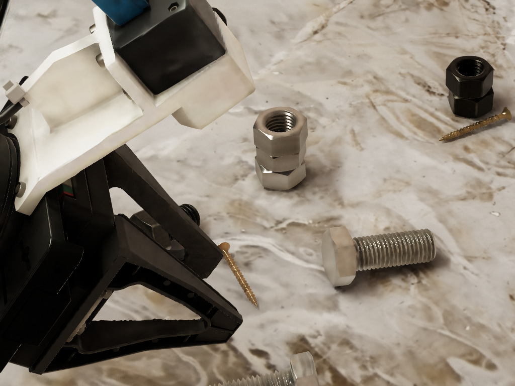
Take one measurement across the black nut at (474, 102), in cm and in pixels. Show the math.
True size ~ 2.2 cm
Endpoints: (449, 104), (493, 101)
Apparent size = sqrt((493 - 449)**2 + (104 - 101)**2) = 44 px
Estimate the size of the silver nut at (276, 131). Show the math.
True size ~ 2.6 cm
Endpoints: (253, 131), (307, 131)
Apparent size = 307 - 253 = 54 px
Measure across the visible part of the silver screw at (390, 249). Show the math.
True size ~ 5.2 cm
Endpoints: (322, 258), (435, 244)
Apparent size = sqrt((435 - 322)**2 + (258 - 244)**2) = 114 px
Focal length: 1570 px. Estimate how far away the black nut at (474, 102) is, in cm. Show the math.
Distance = focal length * true size / apparent size = 1570 * 2.2 / 44 = 78.5 cm
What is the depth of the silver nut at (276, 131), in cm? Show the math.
Distance = focal length * true size / apparent size = 1570 * 2.6 / 54 = 75.6 cm
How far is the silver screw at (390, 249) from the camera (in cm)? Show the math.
Distance = focal length * true size / apparent size = 1570 * 5.2 / 114 = 71.6 cm
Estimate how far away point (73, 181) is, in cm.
55.4
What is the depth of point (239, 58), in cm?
54.4
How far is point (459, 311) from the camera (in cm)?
69.3
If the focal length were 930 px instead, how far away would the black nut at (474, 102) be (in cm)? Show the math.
Distance = focal length * true size / apparent size = 930 * 2.2 / 44 = 46.5 cm
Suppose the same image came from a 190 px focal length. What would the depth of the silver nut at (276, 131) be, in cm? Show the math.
Distance = focal length * true size / apparent size = 190 * 2.6 / 54 = 9.1 cm
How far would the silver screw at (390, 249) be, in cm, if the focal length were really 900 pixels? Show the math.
Distance = focal length * true size / apparent size = 900 * 5.2 / 114 = 41.1 cm
